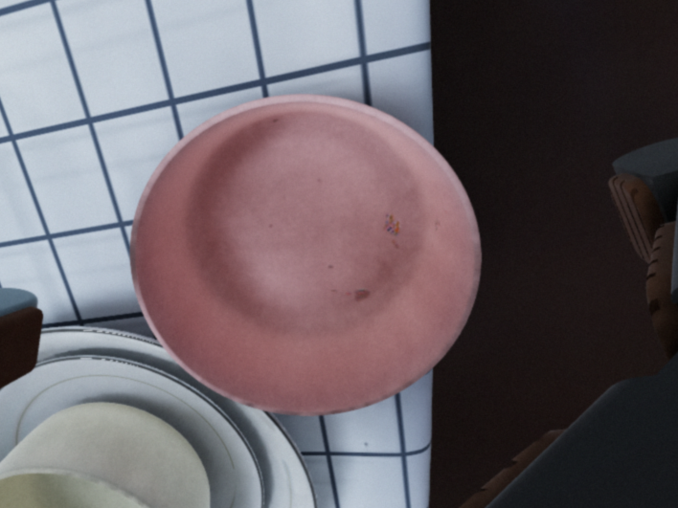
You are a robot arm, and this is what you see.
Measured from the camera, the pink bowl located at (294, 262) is 19.6 cm away.
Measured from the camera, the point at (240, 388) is 16.2 cm away.
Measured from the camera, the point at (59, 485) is 21.9 cm away.
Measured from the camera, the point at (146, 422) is 19.5 cm away.
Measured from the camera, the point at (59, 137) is 17.3 cm away.
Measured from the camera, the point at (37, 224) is 18.5 cm away.
